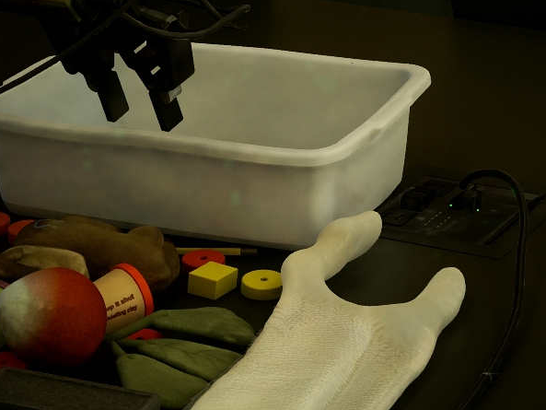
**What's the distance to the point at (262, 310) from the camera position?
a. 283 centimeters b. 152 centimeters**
b. 152 centimeters

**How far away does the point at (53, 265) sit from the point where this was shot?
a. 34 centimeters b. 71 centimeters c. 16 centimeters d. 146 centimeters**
d. 146 centimeters

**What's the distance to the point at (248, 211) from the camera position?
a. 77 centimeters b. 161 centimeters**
b. 161 centimeters

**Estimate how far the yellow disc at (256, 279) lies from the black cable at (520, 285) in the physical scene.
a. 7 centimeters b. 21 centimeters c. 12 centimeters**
b. 21 centimeters

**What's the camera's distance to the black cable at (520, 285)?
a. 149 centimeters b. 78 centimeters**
a. 149 centimeters

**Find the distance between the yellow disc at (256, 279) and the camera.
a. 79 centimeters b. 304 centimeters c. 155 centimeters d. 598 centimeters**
c. 155 centimeters

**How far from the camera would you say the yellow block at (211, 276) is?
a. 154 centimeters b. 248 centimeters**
a. 154 centimeters

